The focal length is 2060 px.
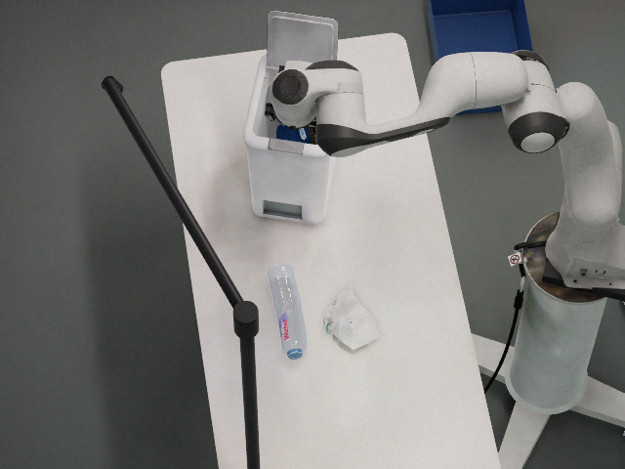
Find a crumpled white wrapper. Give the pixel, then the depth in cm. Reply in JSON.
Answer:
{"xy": [347, 308], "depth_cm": 453.5}

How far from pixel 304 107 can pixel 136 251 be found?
163.6 cm

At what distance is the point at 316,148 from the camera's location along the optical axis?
435.8 centimetres

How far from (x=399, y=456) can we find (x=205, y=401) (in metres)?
1.000

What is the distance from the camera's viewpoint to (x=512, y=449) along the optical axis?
200.14 inches

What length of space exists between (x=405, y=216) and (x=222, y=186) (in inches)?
16.75

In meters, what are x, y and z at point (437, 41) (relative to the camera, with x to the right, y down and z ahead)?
(0.355, -0.545, 5.810)

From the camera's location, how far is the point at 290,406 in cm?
442.7

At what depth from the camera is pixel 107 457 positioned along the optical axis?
203.90 inches

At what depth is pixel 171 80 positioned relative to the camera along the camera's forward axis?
4843 mm

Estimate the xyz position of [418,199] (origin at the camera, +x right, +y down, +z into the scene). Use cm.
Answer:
(24.1, -7.9, 468.5)

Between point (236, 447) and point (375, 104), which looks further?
point (375, 104)

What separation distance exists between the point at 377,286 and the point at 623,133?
4.467 ft

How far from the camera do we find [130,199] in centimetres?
555.2

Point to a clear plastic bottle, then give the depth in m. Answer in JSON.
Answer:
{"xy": [287, 330], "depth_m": 4.456}

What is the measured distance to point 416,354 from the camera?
4.491 metres

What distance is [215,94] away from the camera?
482.5 centimetres

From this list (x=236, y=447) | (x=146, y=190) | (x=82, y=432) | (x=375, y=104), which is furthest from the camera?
(x=146, y=190)

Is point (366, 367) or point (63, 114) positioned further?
point (63, 114)
